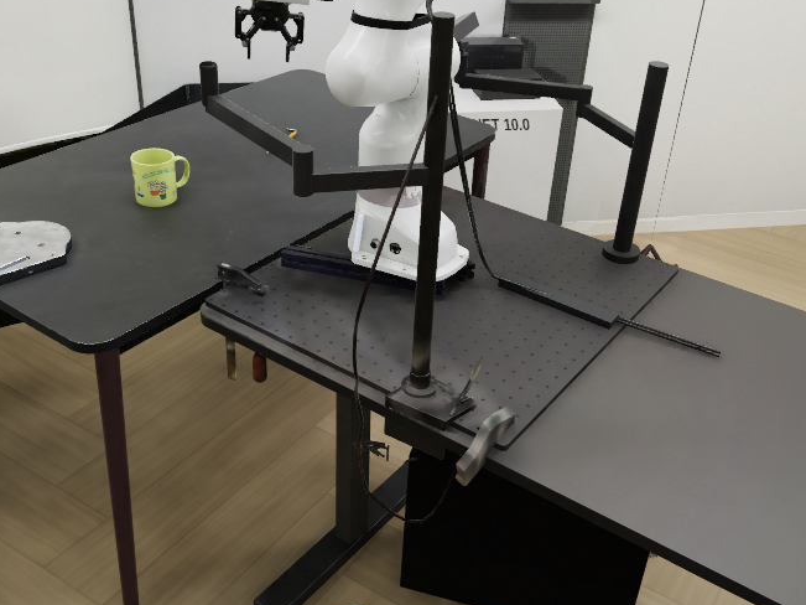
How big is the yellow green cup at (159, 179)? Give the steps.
True size ≈ 12.5 cm
Endpoints: (159, 148), (159, 207)
Size in pixels = 207 - 148 = 59 px
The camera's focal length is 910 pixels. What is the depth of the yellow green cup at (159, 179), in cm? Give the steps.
Distance from the camera = focal length × true size / size in pixels = 910 × 12.5 / 59 = 192.8 cm
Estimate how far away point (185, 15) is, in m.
2.78
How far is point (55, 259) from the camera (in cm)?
165.1
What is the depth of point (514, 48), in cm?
295.3
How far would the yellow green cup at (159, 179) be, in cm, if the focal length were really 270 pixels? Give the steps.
Distance from the camera = focal length × true size / size in pixels = 270 × 12.5 / 59 = 57.2 cm
